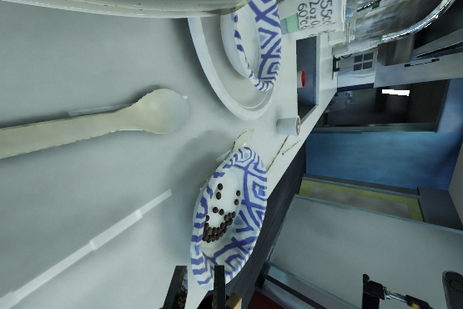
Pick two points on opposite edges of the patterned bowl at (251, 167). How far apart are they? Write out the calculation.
Real span ≈ 14.3 cm
Edges: (210, 289), (245, 147)
Span in the image = √((245 − 210)² + (289 − 147)²) = 146 px
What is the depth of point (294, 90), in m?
0.487
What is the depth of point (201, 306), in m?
0.462
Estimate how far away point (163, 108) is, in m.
0.138
